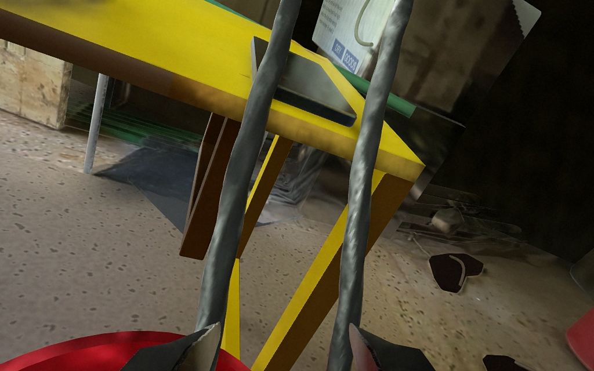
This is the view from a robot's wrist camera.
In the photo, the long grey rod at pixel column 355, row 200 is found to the right of the gripper.
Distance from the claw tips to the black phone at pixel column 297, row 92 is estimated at 15.3 centimeters.
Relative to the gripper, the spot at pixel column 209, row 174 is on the left.
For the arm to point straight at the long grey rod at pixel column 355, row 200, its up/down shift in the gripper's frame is 3.8 centimeters up.
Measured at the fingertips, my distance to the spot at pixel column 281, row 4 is 19.5 centimeters.
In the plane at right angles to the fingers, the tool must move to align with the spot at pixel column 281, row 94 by 0.6 centimeters to the left and 10.3 centimeters up.
